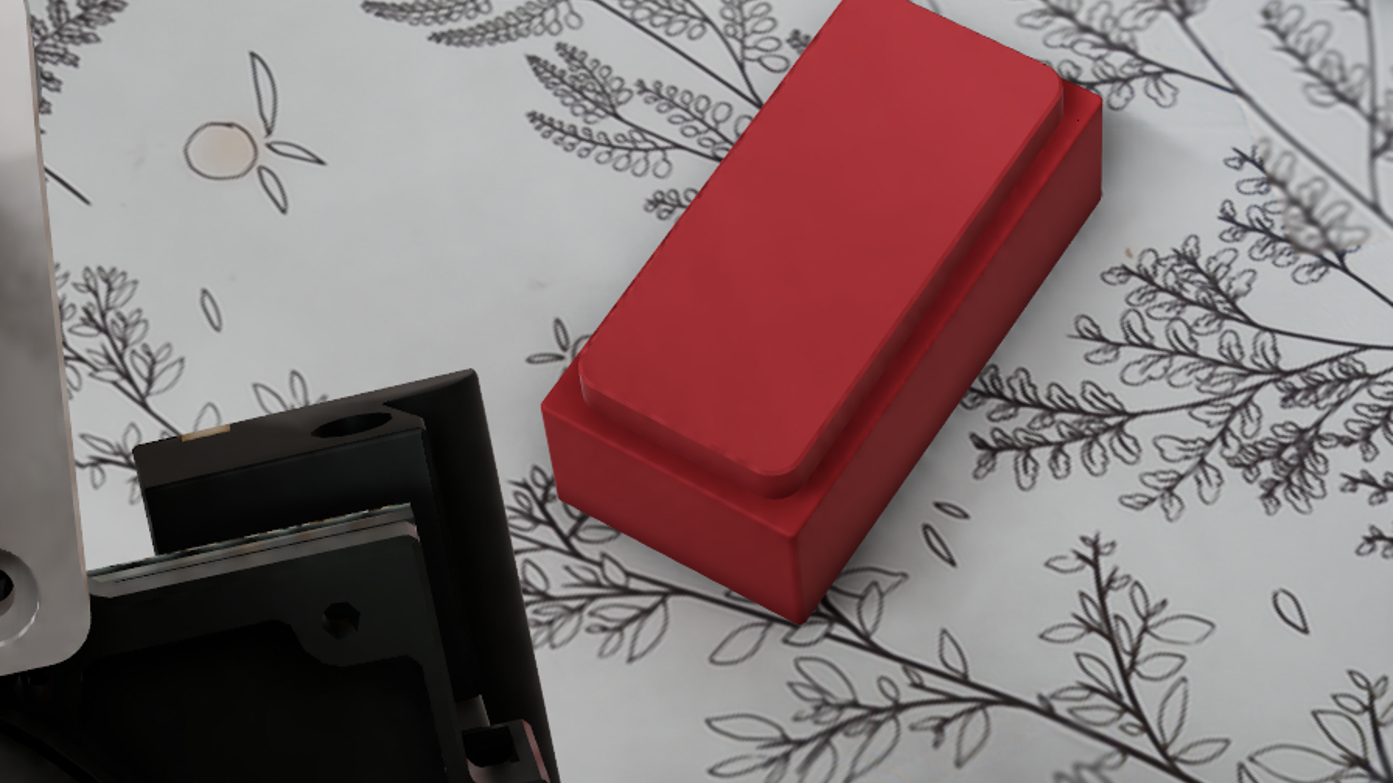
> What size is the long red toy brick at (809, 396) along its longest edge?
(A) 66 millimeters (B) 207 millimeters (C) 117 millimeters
(A) 66 millimeters
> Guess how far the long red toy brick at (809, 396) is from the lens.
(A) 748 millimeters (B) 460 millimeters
(B) 460 millimeters
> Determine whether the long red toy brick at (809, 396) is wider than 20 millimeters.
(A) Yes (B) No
(A) Yes
